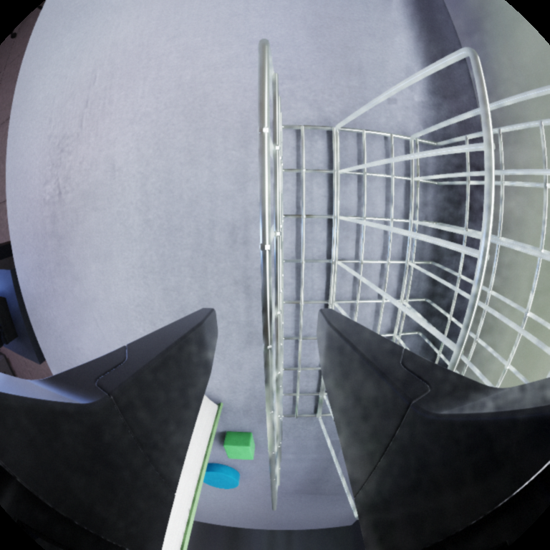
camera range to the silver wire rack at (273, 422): 80 mm
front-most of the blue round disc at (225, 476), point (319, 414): point (319, 414)
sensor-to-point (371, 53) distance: 116 mm
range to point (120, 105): 132 mm
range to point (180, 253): 165 mm
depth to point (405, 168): 142 mm
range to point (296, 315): 175 mm
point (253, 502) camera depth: 281 mm
